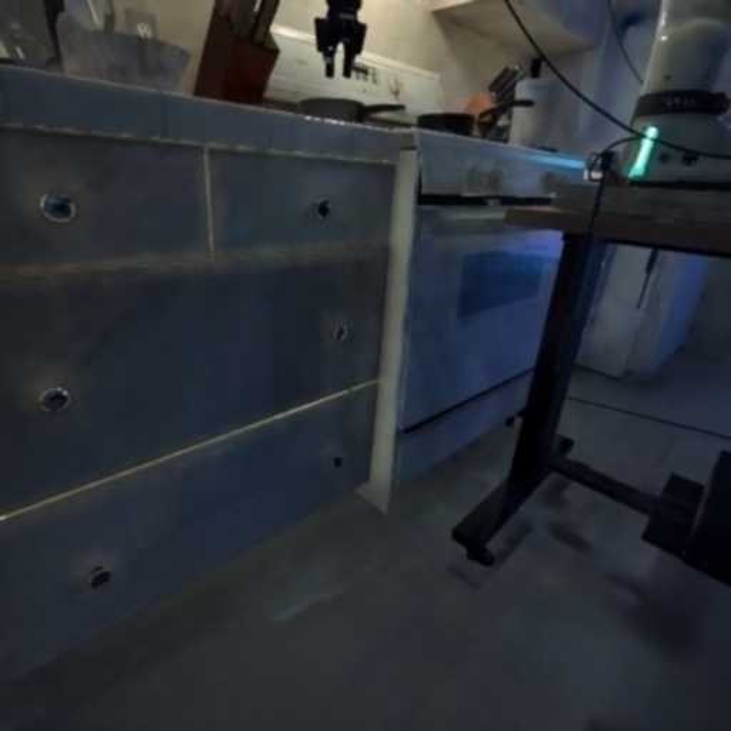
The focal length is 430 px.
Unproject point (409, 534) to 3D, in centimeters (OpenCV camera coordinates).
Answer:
(11.2, 43.6, 111.4)

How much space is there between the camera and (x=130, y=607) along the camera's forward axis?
0.74 metres

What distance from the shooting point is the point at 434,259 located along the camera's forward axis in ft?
2.97

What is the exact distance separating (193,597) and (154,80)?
0.93 metres

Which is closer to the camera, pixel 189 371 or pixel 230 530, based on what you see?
pixel 189 371

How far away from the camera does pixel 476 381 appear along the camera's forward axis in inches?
47.32

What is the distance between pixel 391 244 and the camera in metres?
0.89

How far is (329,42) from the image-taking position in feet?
3.04

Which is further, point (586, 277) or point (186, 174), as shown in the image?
point (586, 277)

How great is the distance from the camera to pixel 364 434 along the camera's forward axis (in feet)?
3.42

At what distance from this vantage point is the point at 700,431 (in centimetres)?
170.1

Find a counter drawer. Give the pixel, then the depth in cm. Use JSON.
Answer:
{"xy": [94, 197], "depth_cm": 51.6}

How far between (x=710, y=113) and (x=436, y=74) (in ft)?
3.42

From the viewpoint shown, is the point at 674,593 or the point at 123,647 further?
the point at 674,593

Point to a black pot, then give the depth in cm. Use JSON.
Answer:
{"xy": [434, 122], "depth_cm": 130.3}

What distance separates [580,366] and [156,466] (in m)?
2.09

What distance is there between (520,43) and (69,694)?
2.46m

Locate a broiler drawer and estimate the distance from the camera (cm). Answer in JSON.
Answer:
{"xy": [467, 420], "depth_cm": 124.0}

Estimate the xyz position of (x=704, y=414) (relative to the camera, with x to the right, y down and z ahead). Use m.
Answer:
(1.440, 0.209, 1.836)

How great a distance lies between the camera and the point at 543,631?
0.90 metres
